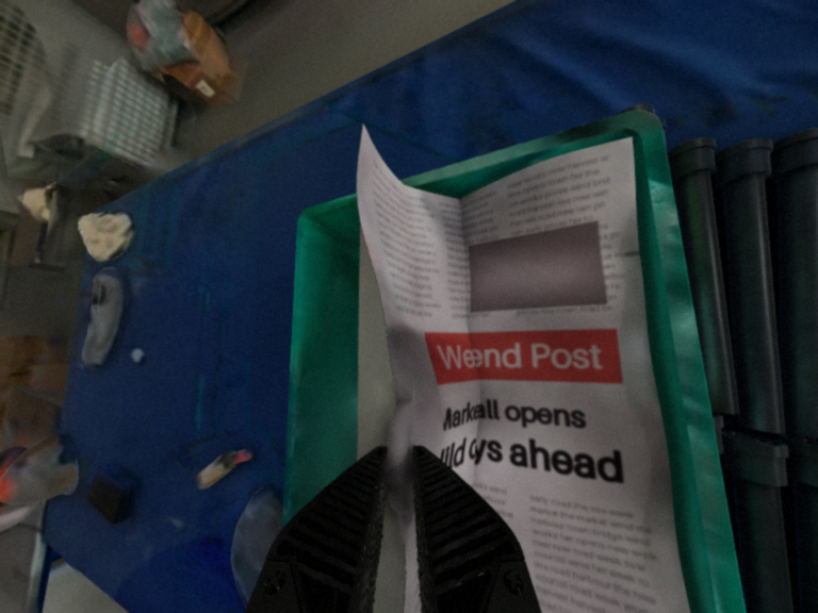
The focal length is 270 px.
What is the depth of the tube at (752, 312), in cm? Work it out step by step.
Physical span ≈ 21.7 cm
Edges: (741, 176), (762, 430)
Span in pixels = √((762 - 741)² + (430 - 176)²) = 255 px
Distance = focal length × physical span / span in pixels = 270 × 21.7 / 255 = 23.0 cm
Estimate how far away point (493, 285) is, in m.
0.209
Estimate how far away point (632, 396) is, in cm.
16.5
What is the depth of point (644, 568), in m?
0.153
